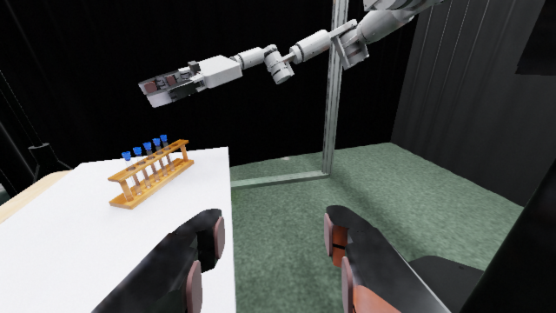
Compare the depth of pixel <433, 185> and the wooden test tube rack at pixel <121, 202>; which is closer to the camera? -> the wooden test tube rack at pixel <121, 202>
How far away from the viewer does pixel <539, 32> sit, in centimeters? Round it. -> approx. 26 centimeters
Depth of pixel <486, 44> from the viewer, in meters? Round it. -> approx. 1.35 meters
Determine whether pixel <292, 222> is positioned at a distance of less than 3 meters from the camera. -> yes
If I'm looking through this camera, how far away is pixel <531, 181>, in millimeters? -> approx. 1220 millimeters
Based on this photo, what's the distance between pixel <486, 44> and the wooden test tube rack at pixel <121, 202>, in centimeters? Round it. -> approx. 214 centimeters
